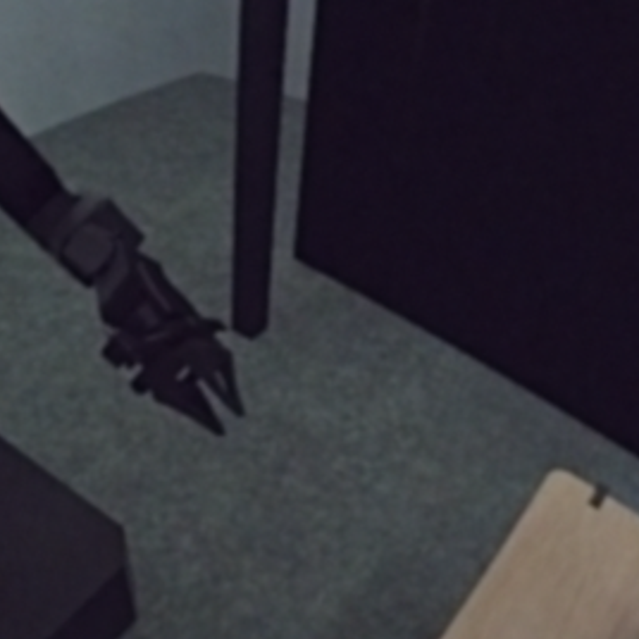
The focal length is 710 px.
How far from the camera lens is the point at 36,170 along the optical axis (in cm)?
85.3

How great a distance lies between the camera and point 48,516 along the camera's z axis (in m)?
1.230

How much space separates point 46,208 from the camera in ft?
3.120

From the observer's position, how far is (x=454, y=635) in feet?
2.310

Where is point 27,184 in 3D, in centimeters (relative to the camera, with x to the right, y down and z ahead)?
(-36.9, -18.8, 85.8)

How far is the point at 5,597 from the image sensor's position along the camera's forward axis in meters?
1.081

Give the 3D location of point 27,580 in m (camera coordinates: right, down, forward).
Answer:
(-0.520, 0.444, 1.114)

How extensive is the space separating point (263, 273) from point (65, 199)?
1.007 metres

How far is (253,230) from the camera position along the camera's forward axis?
1826 mm

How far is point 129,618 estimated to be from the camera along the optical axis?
126.0 cm

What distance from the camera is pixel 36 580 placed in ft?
3.663

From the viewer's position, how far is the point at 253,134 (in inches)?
65.96

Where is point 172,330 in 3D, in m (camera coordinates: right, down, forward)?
(-0.147, 0.009, 0.704)
